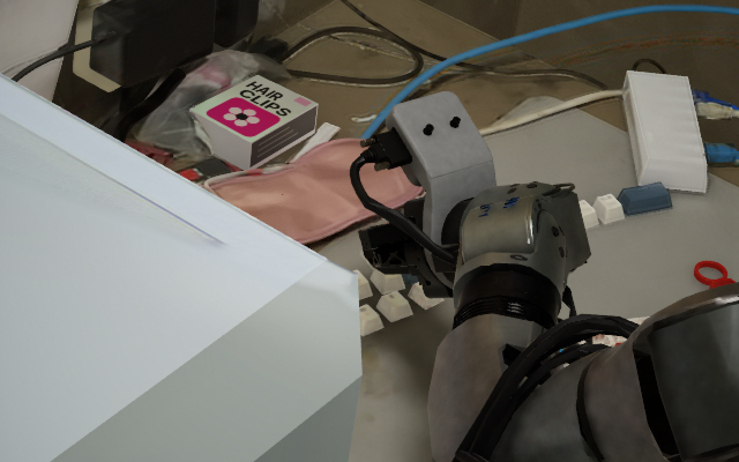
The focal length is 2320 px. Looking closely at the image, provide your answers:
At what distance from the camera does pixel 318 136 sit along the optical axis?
5.463 ft

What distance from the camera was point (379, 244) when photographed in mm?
1397

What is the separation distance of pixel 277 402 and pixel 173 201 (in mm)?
120

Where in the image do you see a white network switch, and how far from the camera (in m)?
[673,126], 1.694 m

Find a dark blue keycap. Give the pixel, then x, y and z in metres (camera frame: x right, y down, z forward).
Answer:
(628, 202), at (0.182, -0.020, 1.634)

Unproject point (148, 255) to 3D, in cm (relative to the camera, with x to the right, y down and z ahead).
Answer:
(-8.8, 1.0, 92.1)

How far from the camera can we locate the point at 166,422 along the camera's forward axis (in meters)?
0.846

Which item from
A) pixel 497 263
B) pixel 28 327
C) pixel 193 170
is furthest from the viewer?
pixel 193 170

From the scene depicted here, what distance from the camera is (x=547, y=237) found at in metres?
1.269

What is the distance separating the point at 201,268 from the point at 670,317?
0.226 metres

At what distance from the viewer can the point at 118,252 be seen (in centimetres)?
92.0

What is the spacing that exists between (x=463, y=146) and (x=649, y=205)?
0.284 meters

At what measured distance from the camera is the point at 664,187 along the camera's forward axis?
1648mm

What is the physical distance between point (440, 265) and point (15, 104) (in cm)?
42.4

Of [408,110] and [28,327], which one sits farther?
[408,110]

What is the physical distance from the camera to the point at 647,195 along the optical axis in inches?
64.54

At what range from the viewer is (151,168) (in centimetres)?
96.7

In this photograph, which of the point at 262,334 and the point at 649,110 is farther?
the point at 649,110

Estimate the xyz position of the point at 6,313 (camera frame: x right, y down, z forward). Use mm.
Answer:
(-138, 31, 884)
